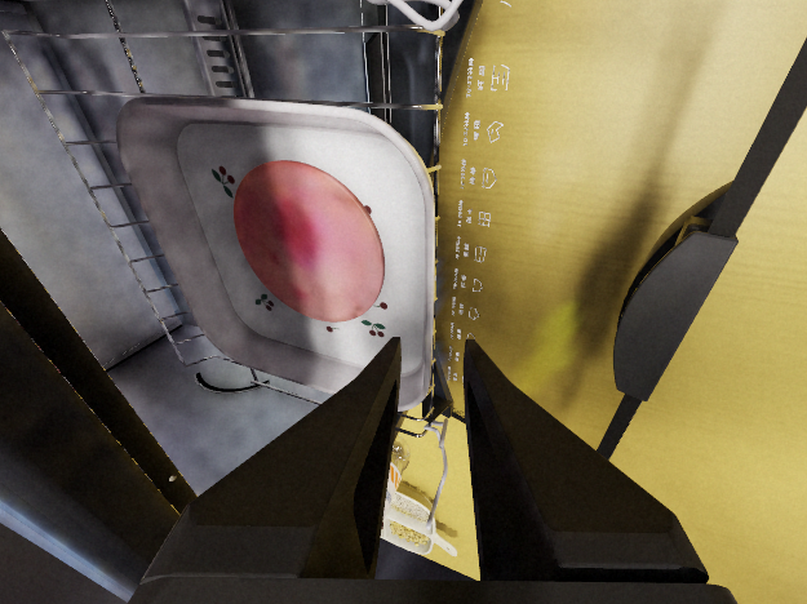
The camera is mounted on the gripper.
Prompt: gripper pushed 3 inches where it points... still short of the white divided plate at (406, 522)? Answer in JSON.
Response: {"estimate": true}

Prompt: In the photo, does the pink oval disc appear to the left of the hand? Answer in JSON.
Response: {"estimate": true}

Prompt: Which is closer to the end-of-arm tool, the white square dish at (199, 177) or pixel (315, 143)? Answer in JSON.
Response: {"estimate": "pixel (315, 143)"}

Prompt: Current distance from fingertips to pixel (409, 83)? (in inches) Answer in JSON.
Response: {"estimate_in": 4.7}

Prompt: Lateral shift needed to align the end effector with the white divided plate at (406, 522)? (in inches) Answer in JSON. Positive means right.
Response: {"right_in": -1.6}

